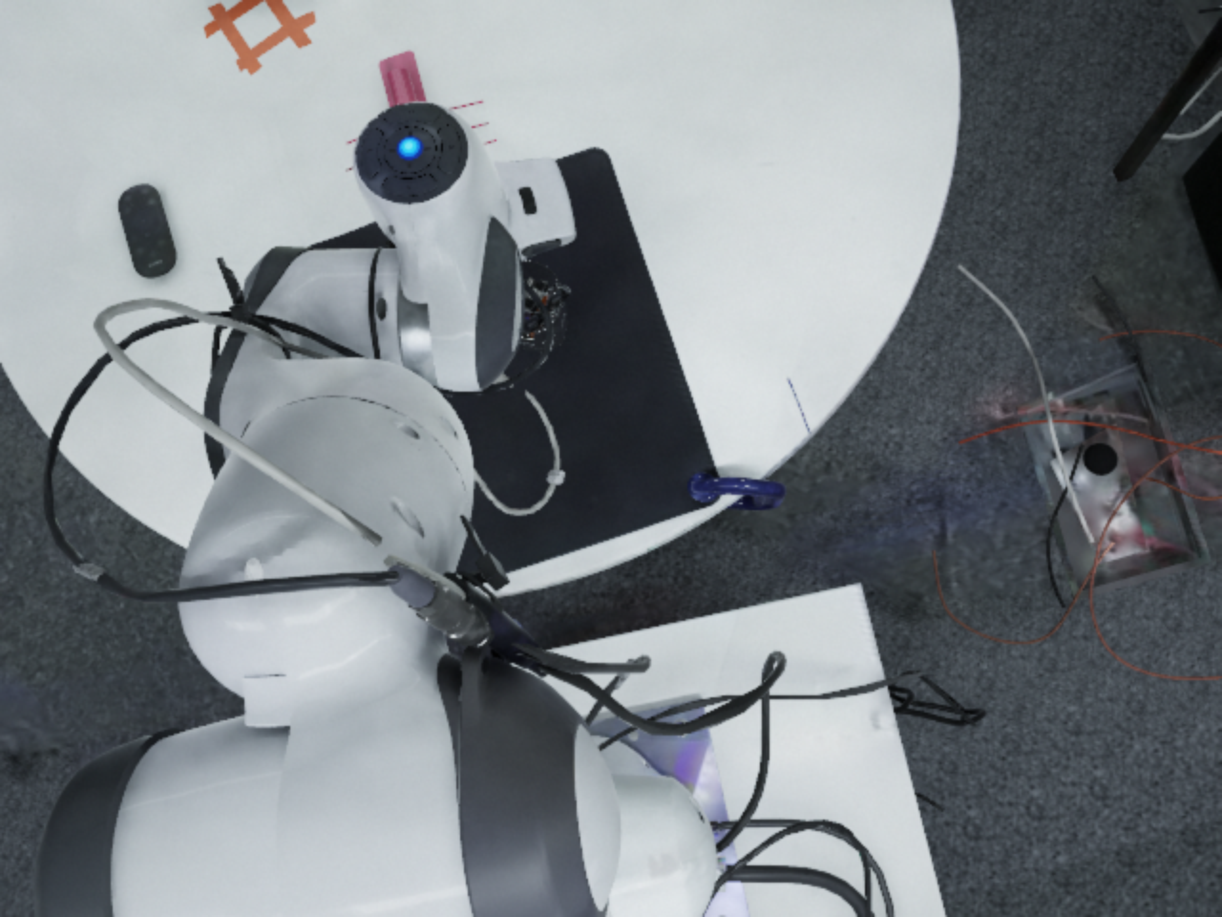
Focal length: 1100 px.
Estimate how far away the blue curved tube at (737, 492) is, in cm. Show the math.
Actual size ≈ 9.9 cm
Endpoints: (687, 487), (782, 498)
Apparent size = √((782 - 687)² + (498 - 487)²) = 96 px
Depth = focal length × actual size / apparent size = 1100 × 9.9 / 96 = 113.4 cm
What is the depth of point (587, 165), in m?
1.240
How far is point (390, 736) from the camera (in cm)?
38.8
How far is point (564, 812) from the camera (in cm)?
37.8
